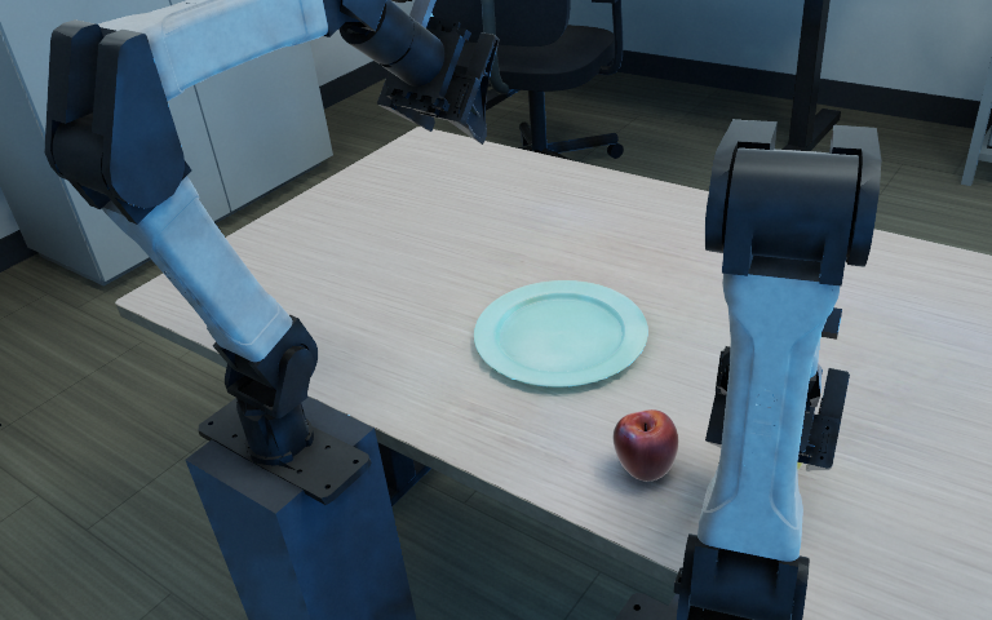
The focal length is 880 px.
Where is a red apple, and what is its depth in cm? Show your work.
Location: (645, 457)
Edges: (638, 412), (655, 480)
Apparent size = √((655 − 638)² + (480 − 412)²) = 70 px
Actual size ≈ 7.9 cm
Depth = focal length × actual size ÷ apparent size = 880 × 7.9 ÷ 70 = 99.3 cm
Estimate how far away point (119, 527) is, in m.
1.924
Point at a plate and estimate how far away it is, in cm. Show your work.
Location: (536, 342)
Edges: (474, 333), (648, 333)
Apparent size = 648 − 474 = 174 px
Actual size ≈ 23.8 cm
Depth = focal length × actual size ÷ apparent size = 880 × 23.8 ÷ 174 = 120.4 cm
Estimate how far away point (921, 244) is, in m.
1.342
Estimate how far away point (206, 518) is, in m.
1.924
